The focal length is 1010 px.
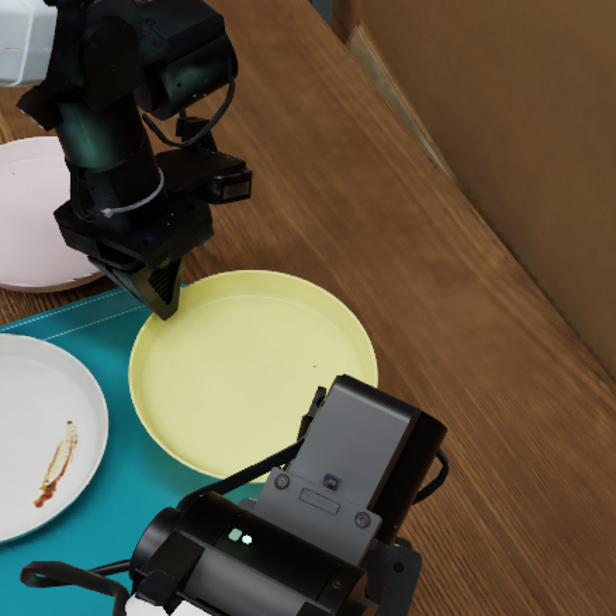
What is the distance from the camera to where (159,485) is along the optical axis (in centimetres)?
76.2

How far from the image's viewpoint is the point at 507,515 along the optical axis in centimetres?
76.8

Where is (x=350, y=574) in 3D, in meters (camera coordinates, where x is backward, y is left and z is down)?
(-0.358, -0.015, 0.095)

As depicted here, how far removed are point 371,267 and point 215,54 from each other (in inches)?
11.84

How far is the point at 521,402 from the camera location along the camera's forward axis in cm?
83.4

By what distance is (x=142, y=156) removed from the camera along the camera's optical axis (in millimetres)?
675

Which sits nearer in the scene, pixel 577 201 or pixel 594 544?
pixel 594 544

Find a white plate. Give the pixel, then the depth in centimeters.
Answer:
[23,453], 76.7 centimeters

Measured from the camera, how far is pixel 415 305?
2.928ft

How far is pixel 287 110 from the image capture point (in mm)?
1045

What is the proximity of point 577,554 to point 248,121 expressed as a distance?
0.54m

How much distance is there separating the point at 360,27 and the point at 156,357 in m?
0.61

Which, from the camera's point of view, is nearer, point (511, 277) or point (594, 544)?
point (594, 544)

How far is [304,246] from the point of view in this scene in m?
0.93

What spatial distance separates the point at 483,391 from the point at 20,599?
1.296 feet

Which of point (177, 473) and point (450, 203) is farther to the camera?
point (450, 203)

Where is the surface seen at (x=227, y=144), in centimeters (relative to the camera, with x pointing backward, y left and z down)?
(-100.7, 8.0, -16.2)

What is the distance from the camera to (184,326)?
2.595ft
